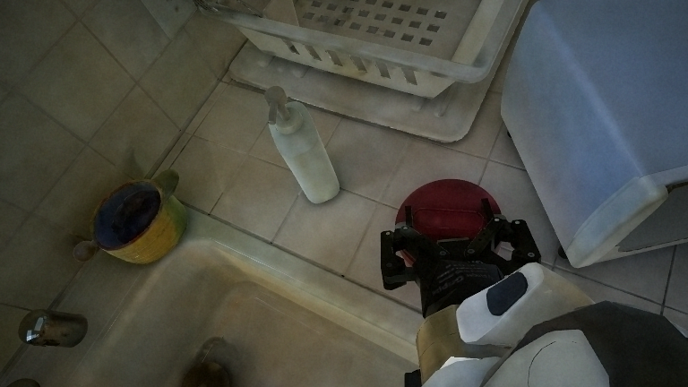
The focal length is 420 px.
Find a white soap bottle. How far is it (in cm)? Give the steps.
Location: (311, 159)
Edge pixels: (285, 161), (323, 144)
Size in the image = √((323 - 285)² + (161 - 144)²) = 42 px
Physical size ≈ 4.9 cm
Distance from the camera = focal length · physical size / size in the image = 420 · 4.9 / 42 = 49.0 cm
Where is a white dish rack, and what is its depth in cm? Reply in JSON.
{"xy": [262, 23], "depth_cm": 56.9}
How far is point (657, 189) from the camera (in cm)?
30.3
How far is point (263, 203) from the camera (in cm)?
59.6
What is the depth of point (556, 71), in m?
0.39
